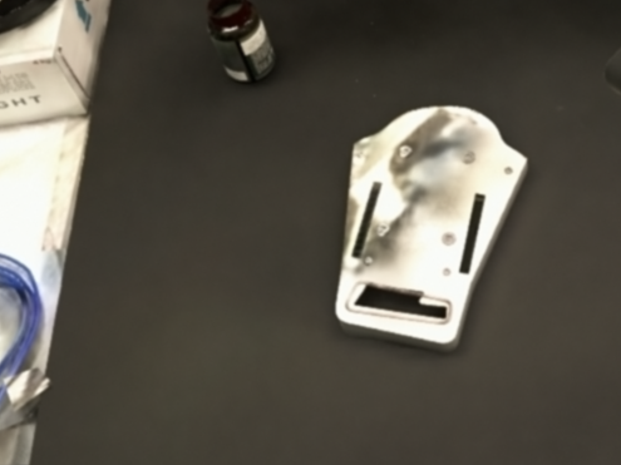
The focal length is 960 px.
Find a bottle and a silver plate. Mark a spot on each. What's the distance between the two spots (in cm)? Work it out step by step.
Bottle: pixel (232, 31), depth ≈ 112.5 cm
Silver plate: pixel (445, 157), depth ≈ 103.4 cm
Difference across the image ≈ 27.7 cm
Depth difference = 112.5 - 103.4 = 9.1 cm
Total distance = sqrt(difference across the image^2 + depth difference^2) = sqrt(27.7^2 + 9.1^2) = 29.2 cm
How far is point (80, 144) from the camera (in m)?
1.239
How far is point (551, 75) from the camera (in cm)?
109.4
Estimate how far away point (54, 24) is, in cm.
121.8
